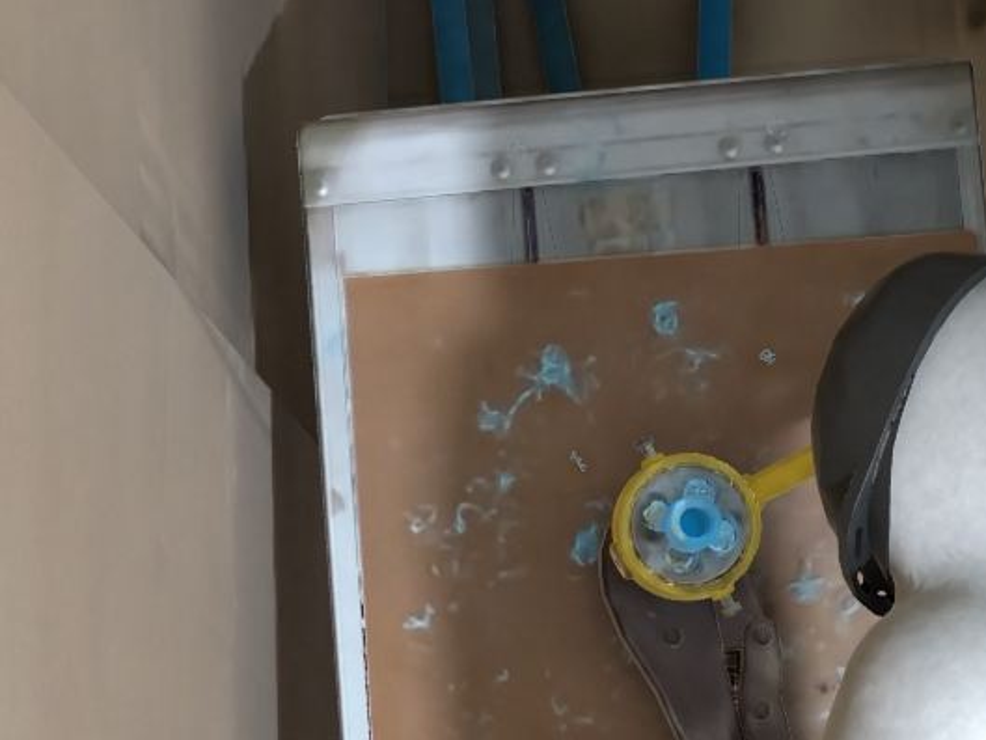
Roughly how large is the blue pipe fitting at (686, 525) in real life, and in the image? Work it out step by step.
Real span ~ 2.3 cm
Opposite edges: (666, 536), (718, 510)
Span in the image = sqrt((718 - 666)**2 + (536 - 510)**2) = 58 px
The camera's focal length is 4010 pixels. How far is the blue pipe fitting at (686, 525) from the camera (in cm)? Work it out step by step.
Depth = focal length * real span / span in the image = 4010 * 2.3 / 58 = 159.0 cm
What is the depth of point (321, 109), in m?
2.110
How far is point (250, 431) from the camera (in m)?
1.690
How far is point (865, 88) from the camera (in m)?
1.688
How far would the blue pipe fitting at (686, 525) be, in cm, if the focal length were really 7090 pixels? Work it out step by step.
Depth = focal length * real span / span in the image = 7090 * 2.3 / 58 = 281.2 cm
